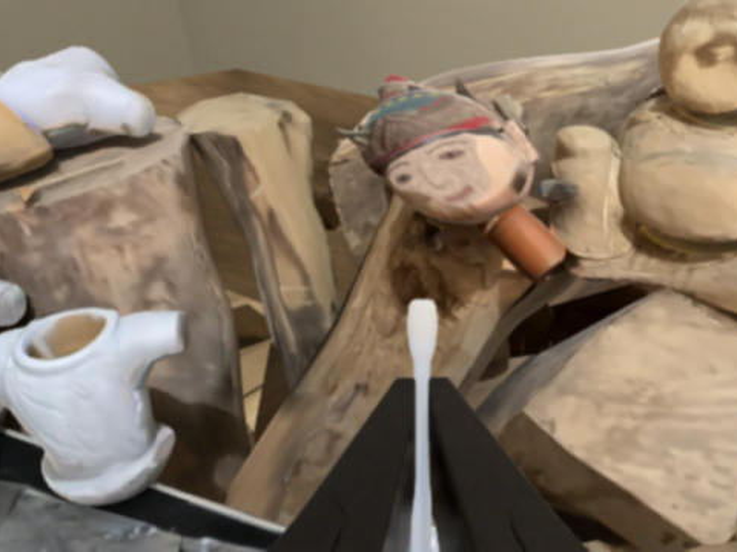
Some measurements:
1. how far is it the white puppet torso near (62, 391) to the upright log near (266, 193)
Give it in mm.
237 mm
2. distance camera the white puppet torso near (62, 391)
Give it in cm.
25.4 cm
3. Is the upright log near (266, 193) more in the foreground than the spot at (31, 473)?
no
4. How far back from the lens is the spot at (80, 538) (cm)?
28.1 cm
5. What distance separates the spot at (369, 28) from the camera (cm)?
182.7 cm
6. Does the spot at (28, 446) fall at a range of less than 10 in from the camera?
no
